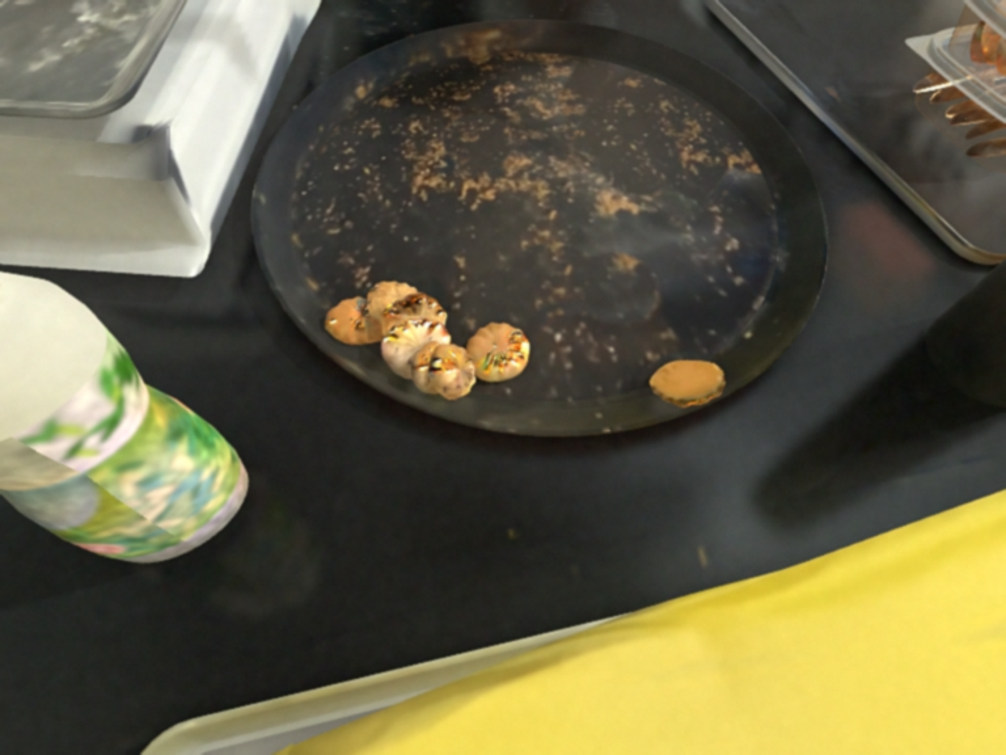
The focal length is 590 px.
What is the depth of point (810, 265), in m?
0.401
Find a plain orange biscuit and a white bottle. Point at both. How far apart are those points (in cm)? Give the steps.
Plain orange biscuit: at (675, 376), depth ≈ 35.4 cm
White bottle: at (108, 427), depth ≈ 21.5 cm
Gap in the image plane ≈ 24.7 cm
Depth gap = 35.4 - 21.5 = 13.9 cm
Straight-line distance = √(gap in the image plane² + depth gap²) = √(24.7² + 13.9²) = 28.3 cm
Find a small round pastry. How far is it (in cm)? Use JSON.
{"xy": [487, 349], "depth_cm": 36.0}
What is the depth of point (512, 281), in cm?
40.0
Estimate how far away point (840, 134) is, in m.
0.481
